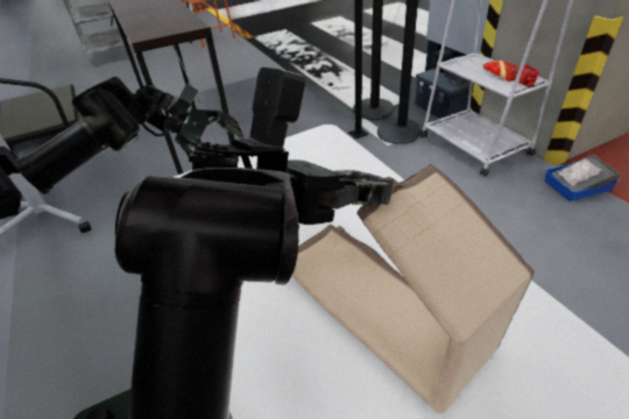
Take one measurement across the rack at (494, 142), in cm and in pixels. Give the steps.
Actual size ≈ 61.8 cm
Edges: (436, 65), (548, 93)
Size in the image = √((548 - 436)² + (93 - 65)²) = 115 px
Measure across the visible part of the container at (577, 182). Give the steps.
Actual size ≈ 19.3 cm
Edges: (576, 162), (587, 196)
Size in the image = √((587 - 576)² + (196 - 162)²) = 36 px
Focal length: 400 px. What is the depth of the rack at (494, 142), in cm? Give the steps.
Distance from the camera = focal length × actual size / size in the image = 400 × 61.8 / 115 = 215.0 cm
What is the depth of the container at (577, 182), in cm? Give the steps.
Distance from the camera = focal length × actual size / size in the image = 400 × 19.3 / 36 = 214.4 cm
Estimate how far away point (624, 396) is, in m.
0.613
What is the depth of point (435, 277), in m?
0.503
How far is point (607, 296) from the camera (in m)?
1.661
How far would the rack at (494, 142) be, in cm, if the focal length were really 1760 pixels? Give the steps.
Distance from the camera = focal length × actual size / size in the image = 1760 × 61.8 / 115 = 945.8 cm
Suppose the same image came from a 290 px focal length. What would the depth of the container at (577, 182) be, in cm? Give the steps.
Distance from the camera = focal length × actual size / size in the image = 290 × 19.3 / 36 = 155.5 cm
